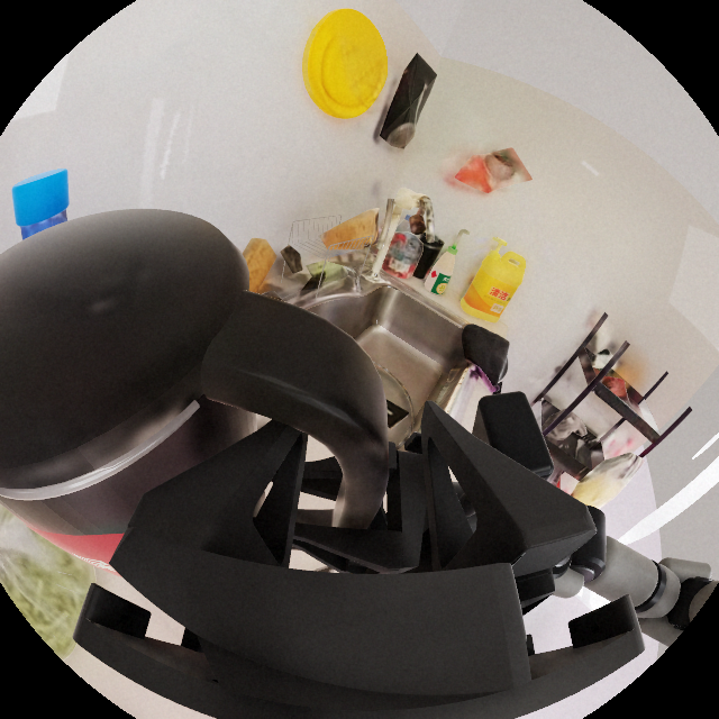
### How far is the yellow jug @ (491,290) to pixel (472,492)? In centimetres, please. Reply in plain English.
88.5 cm

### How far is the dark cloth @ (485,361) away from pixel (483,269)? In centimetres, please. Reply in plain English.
roughly 31.7 cm

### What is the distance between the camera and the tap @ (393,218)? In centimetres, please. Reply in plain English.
Maybe 72.8 cm.

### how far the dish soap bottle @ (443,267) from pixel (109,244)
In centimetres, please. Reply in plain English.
About 90.0 cm apart.

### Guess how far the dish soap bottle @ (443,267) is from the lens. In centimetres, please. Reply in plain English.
Approximately 86.0 cm.

